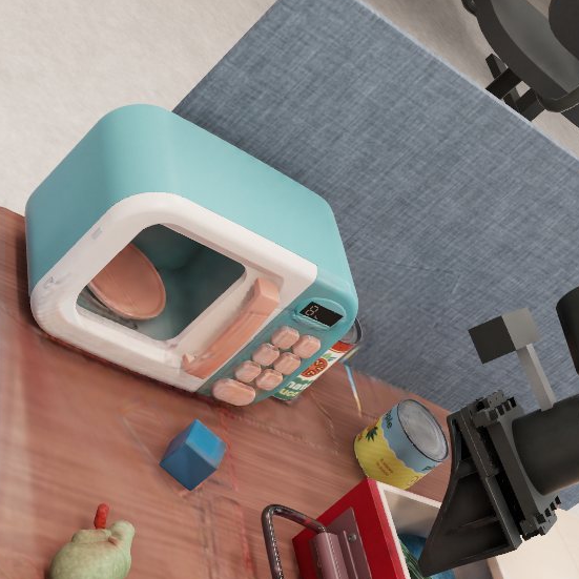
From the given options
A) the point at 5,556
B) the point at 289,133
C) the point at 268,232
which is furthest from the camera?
the point at 289,133

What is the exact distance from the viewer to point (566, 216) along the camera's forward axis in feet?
3.63

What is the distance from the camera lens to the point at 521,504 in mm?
854

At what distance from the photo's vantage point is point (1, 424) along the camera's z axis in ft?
2.75

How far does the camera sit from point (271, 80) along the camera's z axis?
945 mm

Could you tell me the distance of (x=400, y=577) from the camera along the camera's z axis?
877mm

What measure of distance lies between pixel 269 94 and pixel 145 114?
0.337ft

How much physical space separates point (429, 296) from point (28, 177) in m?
1.27

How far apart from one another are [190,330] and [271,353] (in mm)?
64

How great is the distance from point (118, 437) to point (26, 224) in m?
0.17

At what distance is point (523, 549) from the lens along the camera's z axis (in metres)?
0.98

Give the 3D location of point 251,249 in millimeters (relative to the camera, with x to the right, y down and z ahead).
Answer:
(-26, -27, 885)

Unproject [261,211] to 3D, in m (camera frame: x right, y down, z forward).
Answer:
(-0.020, -0.055, 0.915)

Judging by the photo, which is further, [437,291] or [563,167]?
[437,291]

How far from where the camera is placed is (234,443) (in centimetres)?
99.6

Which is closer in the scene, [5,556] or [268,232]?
[5,556]

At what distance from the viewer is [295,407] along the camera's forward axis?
108.8 centimetres
